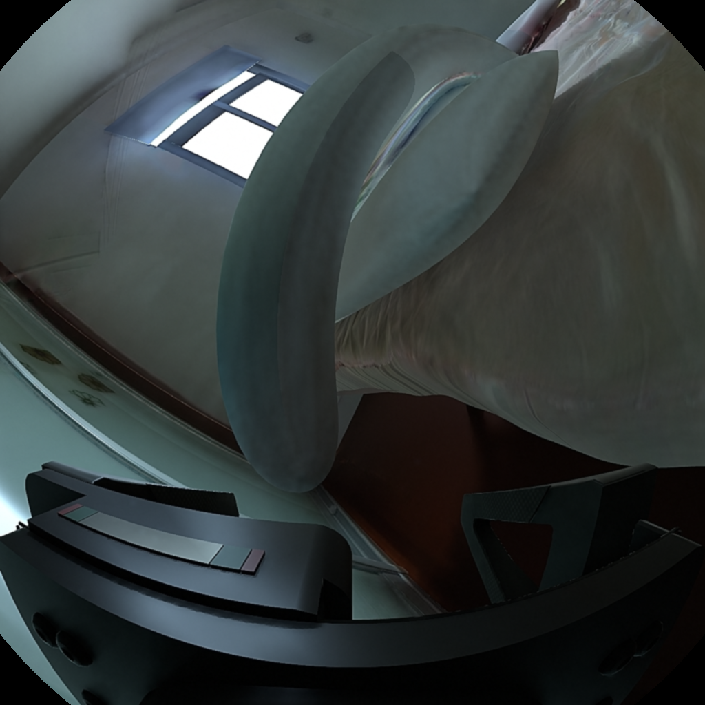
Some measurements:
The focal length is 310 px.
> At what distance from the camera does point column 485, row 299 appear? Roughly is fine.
14 centimetres
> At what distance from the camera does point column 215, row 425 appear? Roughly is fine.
126 centimetres
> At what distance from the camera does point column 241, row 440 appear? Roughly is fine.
10 centimetres
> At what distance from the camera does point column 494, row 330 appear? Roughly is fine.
13 centimetres
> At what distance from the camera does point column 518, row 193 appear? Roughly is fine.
13 centimetres
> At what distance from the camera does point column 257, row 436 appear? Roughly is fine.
10 centimetres
